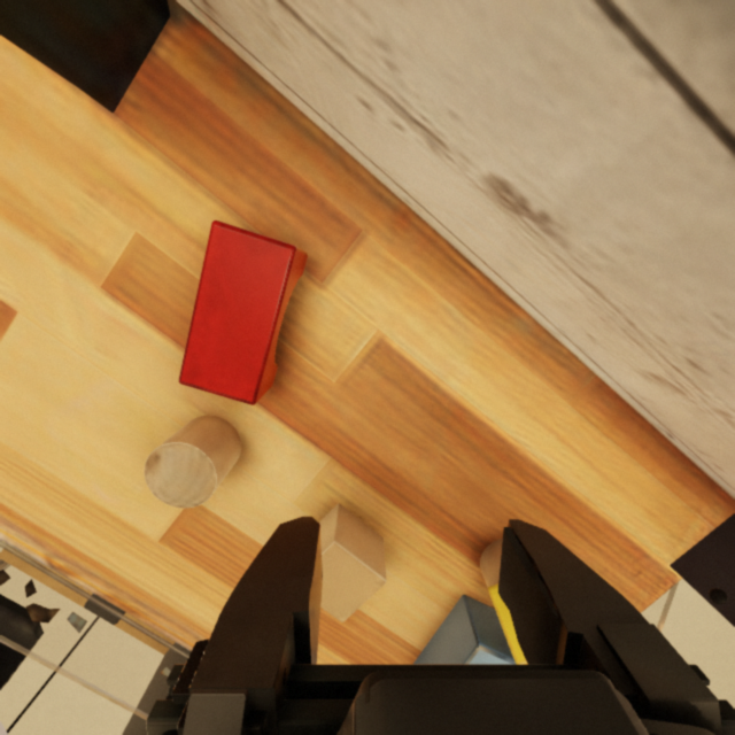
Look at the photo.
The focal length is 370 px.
Can you tell how far pixel (151, 248) is from the camera (millimeters)?
156 millimetres
Let me know the depth of the red arch block at (250, 296). Use millimeters.
131 millimetres
how far away is pixel (37, 154) from the camera in this shot
Use millimeters.
147 millimetres
What's the spatial distance between pixel (152, 420) and the cylinder at (204, 450) (millimeters)?
47 millimetres
By what amount is pixel (254, 428) deeper than the cylinder at (204, 450) (millimeters)?
29 millimetres
